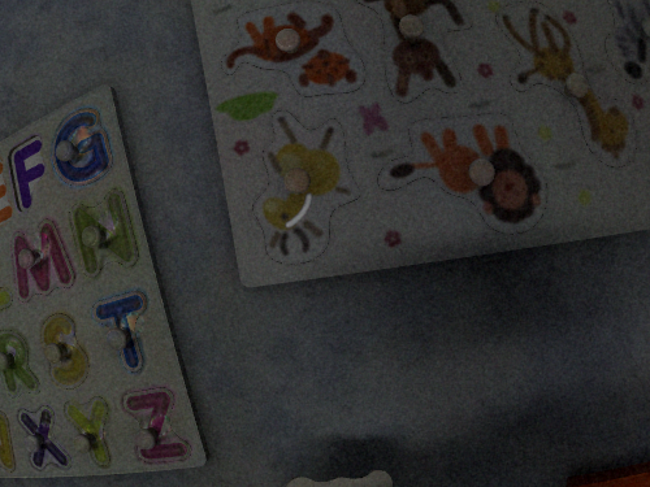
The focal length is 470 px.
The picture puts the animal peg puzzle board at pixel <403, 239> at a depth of 8.8in.
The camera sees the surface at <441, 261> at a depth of 9.0in.
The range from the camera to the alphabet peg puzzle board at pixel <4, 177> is 9.8in.
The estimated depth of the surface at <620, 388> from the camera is 8.5in.
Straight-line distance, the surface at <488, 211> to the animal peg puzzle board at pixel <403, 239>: 1.7in.
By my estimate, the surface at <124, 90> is 9.7in from the camera.
